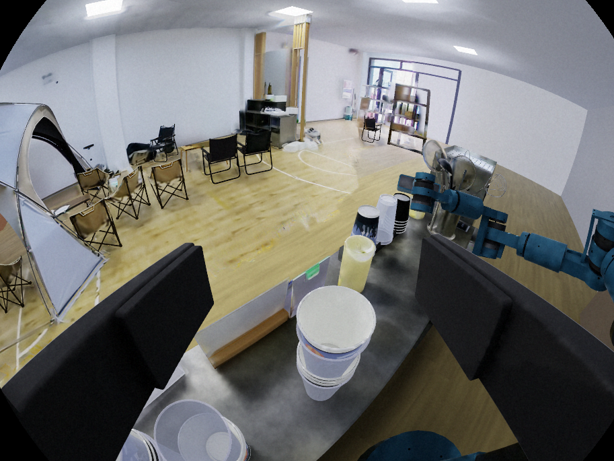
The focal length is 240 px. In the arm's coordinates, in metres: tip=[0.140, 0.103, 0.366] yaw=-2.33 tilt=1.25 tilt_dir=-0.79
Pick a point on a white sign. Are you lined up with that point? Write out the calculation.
White sign: pixel (252, 317)
Spot straight below the gripper: (300, 437)
Gap right in the picture ≈ -0.099 m
Gap up in the picture ≈ 0.218 m
Picture right, in the arm's axes = (cos(yaw), sin(yaw)) = (cos(-2.33), sin(-2.33)) = (-0.688, -0.725)
Picture up, in the arm's axes = (-sin(yaw), cos(yaw)) = (0.725, -0.688)
Move = gap right × picture right + gap up × picture up = -0.099 × (-0.688, -0.725) + 0.218 × (0.725, -0.688) = (0.226, -0.078) m
Goal = tip + move = (0.140, 0.103) + (0.226, -0.078) = (0.366, 0.025) m
Distance to move = √(0.226² + (-0.078)²) = 0.239 m
Lined up (within 0.02 m)? 0.239 ≥ 0.02, so no
